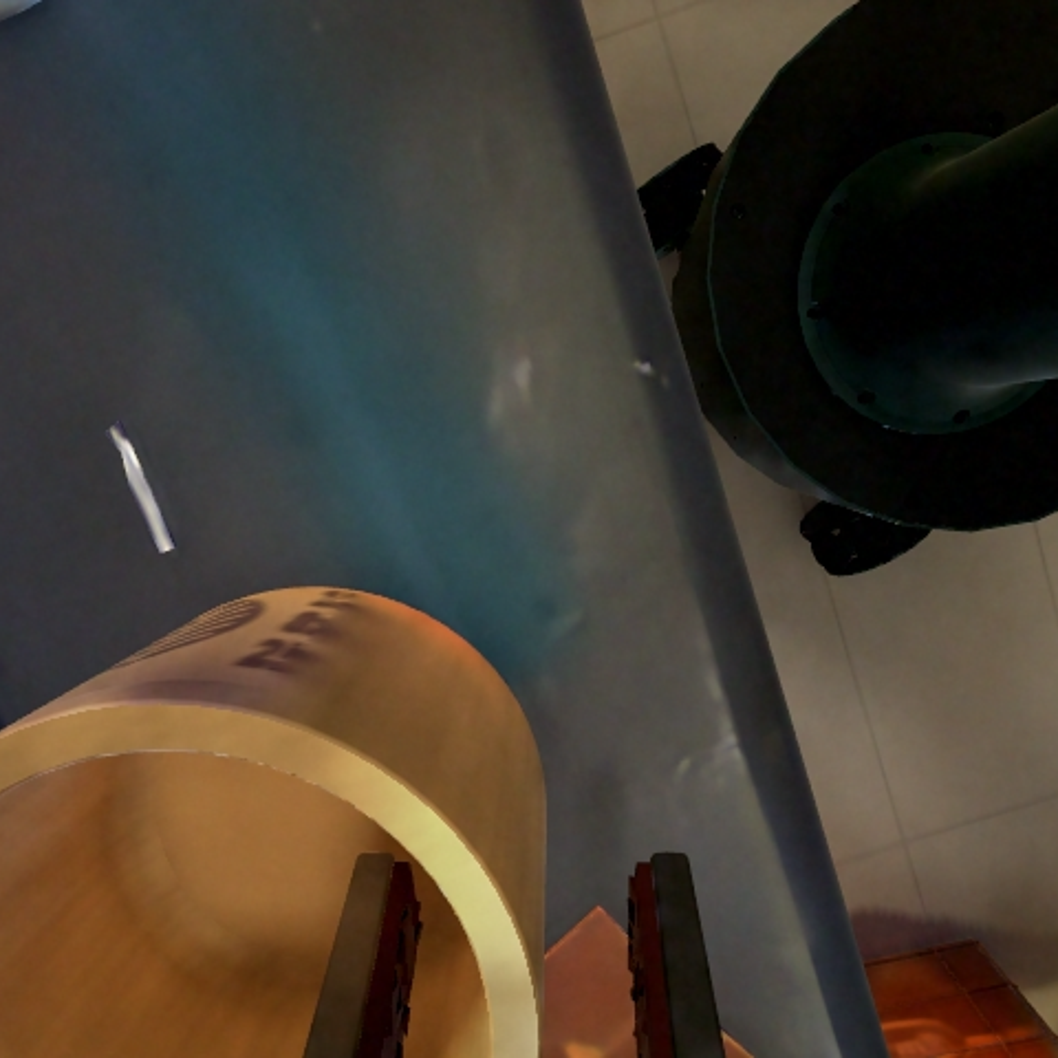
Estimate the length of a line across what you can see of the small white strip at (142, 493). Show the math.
Actual span ≈ 2.5 cm
Endpoints: (112, 425), (168, 551)
Span in the image = √((168 − 112)² + (551 − 425)²) = 138 px
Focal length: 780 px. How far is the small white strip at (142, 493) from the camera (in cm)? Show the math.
Distance = focal length × actual span / span in the image = 780 × 2.5 / 138 = 14.1 cm
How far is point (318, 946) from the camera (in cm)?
15.3
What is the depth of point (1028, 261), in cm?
42.7
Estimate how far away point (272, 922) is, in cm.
15.2
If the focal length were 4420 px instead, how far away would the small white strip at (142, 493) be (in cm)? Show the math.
Distance = focal length × actual span / span in the image = 4420 × 2.5 / 138 = 80.1 cm
